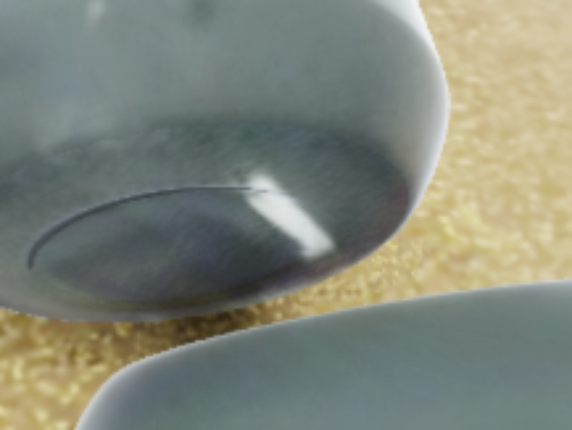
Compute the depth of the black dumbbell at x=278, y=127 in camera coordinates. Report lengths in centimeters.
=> 8.3
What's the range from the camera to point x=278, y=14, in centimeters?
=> 7.8
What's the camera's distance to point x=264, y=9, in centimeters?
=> 7.7
